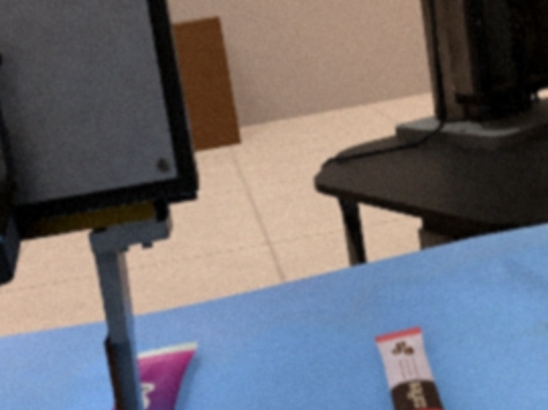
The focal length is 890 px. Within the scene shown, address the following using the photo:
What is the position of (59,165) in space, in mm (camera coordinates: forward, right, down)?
(284, -69, -13)

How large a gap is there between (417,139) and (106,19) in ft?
2.64

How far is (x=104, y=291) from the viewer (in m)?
0.30

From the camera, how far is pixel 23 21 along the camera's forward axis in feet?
0.92

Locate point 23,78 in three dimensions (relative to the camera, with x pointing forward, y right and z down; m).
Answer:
(0.280, -0.080, -0.041)

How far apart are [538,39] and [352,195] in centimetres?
33.3

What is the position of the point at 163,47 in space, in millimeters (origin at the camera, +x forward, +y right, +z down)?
(283, -36, -51)

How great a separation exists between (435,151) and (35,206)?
0.75 meters

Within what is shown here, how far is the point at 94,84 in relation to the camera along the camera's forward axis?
0.28 metres

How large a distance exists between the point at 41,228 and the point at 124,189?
3.1 cm

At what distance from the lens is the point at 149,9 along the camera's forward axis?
0.923 feet

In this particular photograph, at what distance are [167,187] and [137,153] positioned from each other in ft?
0.05

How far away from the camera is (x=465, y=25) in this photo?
952 mm

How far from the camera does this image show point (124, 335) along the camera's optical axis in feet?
0.98

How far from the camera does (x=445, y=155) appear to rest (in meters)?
0.96

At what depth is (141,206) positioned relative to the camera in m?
0.29

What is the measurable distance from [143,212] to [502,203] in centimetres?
50.3

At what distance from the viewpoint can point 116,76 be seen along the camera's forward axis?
0.28m
